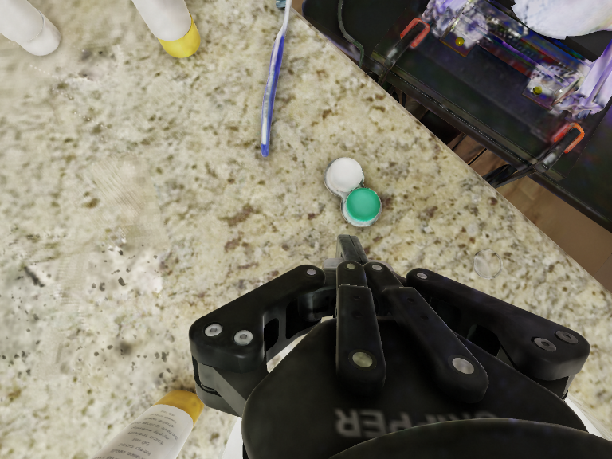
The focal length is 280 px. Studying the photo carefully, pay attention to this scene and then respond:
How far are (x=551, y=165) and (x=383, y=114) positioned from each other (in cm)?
24.1

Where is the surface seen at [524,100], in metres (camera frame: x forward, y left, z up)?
(0.388, -0.304, 0.180)

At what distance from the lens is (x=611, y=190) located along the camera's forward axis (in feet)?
1.268

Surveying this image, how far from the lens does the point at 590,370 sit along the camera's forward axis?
0.800 feet

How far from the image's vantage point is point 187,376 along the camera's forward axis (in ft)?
0.776

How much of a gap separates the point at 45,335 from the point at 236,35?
32.7cm

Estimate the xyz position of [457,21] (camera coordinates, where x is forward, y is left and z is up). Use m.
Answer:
(0.375, -0.204, 0.279)

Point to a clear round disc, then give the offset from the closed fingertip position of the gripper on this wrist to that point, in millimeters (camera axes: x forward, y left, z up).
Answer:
(488, 268), offset (81, -140, -23)

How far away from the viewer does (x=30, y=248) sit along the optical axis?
0.815ft

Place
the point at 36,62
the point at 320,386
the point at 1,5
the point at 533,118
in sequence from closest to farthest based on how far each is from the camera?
the point at 320,386, the point at 1,5, the point at 36,62, the point at 533,118

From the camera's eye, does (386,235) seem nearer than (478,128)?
Yes

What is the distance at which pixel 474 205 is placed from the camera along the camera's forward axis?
0.860 ft

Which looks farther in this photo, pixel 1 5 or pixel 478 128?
pixel 478 128

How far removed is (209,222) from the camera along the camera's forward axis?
255 mm

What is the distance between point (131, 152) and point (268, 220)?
0.145 metres

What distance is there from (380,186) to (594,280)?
8.34 inches

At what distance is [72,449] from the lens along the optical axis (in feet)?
0.745

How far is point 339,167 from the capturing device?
24.8 centimetres
